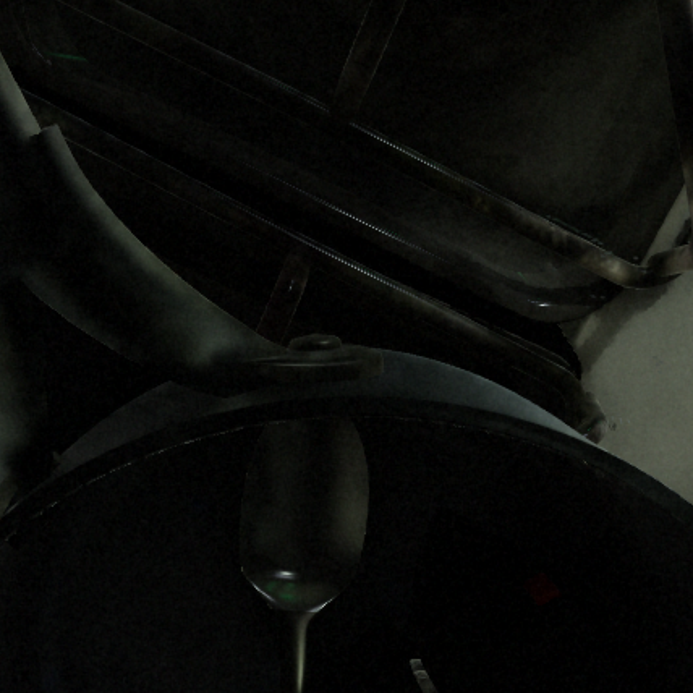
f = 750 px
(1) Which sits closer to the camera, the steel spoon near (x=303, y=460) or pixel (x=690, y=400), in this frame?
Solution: steel spoon near (x=303, y=460)
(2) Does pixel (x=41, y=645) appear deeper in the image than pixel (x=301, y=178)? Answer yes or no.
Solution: No
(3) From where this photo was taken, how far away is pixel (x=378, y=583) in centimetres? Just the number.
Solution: 19.3
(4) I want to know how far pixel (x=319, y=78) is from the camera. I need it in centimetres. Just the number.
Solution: 25.1
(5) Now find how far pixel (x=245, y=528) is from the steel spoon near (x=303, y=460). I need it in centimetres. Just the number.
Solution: 2.2
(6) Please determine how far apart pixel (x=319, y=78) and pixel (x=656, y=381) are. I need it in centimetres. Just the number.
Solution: 14.0
